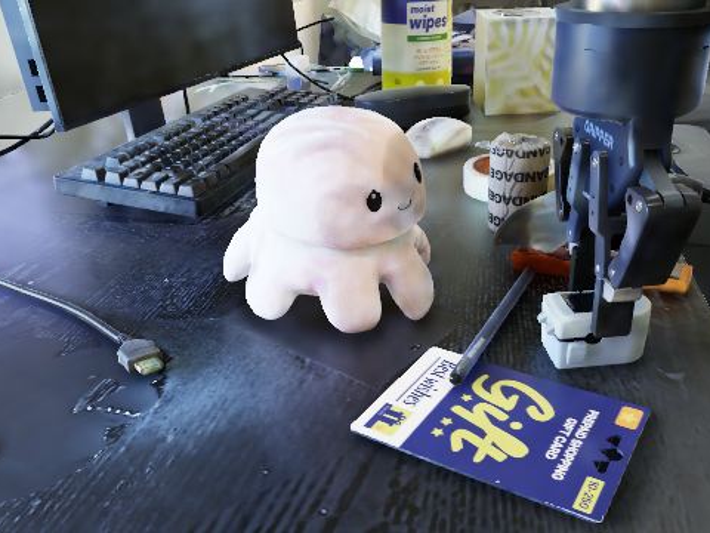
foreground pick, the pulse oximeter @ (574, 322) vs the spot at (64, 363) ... the pulse oximeter @ (574, 322)
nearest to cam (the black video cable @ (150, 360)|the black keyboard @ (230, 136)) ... the black video cable
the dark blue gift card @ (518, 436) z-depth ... 34.5cm
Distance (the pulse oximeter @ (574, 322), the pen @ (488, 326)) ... 6.2cm
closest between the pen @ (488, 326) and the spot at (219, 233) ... the pen @ (488, 326)
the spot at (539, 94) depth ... 94.6cm
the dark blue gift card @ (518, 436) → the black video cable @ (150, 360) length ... 22.3cm
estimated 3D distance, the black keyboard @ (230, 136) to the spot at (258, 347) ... 40.6cm
